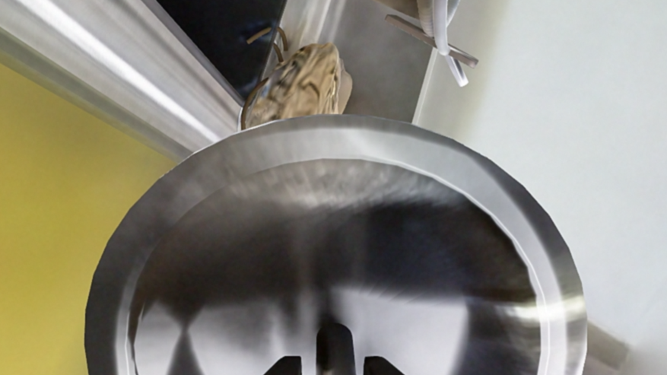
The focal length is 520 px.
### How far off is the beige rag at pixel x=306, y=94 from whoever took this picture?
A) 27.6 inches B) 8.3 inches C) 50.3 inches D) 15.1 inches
D) 15.1 inches

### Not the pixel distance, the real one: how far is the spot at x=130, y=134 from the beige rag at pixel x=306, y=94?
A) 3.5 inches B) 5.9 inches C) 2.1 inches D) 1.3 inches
B) 5.9 inches

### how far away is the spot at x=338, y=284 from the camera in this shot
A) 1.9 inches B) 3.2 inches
B) 3.2 inches

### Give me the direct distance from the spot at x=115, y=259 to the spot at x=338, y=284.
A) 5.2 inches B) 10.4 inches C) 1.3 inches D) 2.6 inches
C) 1.3 inches

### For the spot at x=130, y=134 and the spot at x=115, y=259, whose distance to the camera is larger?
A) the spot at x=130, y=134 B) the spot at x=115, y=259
A) the spot at x=130, y=134

